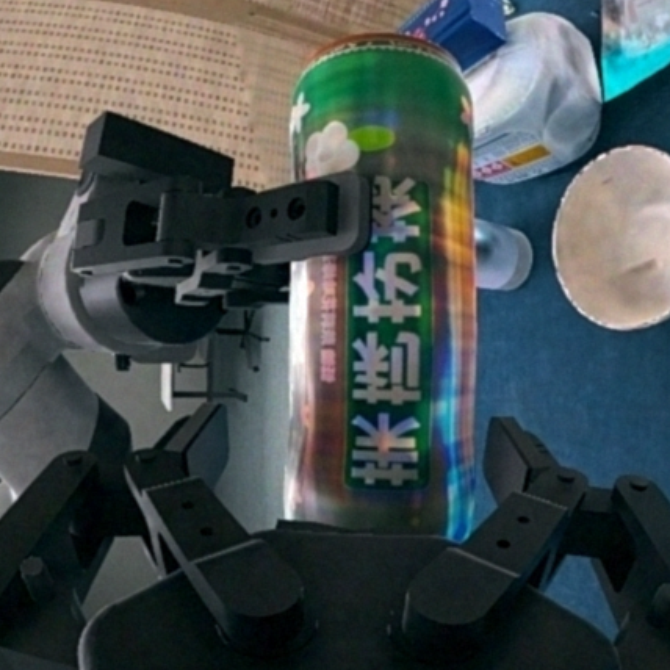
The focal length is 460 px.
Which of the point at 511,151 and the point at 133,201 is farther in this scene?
the point at 511,151

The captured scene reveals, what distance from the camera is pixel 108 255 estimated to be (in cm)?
13.5

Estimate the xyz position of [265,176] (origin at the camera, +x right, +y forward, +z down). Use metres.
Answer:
(-0.141, 0.878, -0.315)

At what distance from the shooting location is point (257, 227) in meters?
0.126

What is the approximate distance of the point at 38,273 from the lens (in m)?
0.242

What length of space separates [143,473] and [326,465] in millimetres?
49

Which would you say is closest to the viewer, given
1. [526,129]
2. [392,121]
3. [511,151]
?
[392,121]

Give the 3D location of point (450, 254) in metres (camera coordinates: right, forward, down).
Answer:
(0.032, 0.127, -0.023)

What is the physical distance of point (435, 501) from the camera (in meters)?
0.117

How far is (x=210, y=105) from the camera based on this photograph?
0.833 m

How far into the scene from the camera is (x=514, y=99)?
257 millimetres

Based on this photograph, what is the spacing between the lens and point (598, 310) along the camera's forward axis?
0.891 ft

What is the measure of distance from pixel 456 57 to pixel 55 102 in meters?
0.784

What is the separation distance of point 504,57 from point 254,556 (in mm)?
308

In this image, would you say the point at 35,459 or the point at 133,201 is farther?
the point at 35,459

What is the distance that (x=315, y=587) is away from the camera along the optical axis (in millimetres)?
67

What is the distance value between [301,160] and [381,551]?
4.36 inches
